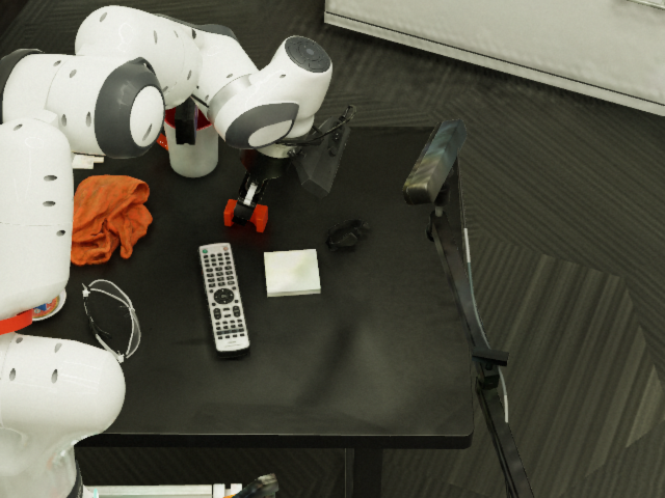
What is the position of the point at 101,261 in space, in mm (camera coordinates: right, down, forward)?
(-339, 19, 2612)

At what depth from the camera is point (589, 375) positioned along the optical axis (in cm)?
354.8

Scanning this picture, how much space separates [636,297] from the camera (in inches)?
145.04

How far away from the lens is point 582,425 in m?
3.466

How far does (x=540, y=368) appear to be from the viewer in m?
3.556

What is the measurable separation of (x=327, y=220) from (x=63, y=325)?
429 millimetres

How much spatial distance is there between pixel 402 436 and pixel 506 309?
126.9 centimetres

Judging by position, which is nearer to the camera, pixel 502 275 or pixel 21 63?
pixel 21 63

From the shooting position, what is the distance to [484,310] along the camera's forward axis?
365.1 centimetres

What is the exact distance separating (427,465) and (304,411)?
99.6 cm

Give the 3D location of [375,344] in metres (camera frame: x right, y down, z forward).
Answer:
(0.061, 0.136, 2.523)

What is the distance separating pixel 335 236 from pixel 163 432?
43.0 cm

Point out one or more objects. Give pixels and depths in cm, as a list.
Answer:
- orange cloth (108, 216): 264.8 cm
- clear safety glasses (109, 286): 256.8 cm
- remote control (231, 306): 254.0 cm

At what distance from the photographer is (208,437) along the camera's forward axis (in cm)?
242.1

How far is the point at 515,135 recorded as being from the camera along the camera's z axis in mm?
3987

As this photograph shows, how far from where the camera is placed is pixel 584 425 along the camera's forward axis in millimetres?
3466

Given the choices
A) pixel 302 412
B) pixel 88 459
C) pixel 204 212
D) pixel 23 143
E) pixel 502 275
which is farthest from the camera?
pixel 502 275

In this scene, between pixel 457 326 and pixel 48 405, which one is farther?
pixel 457 326
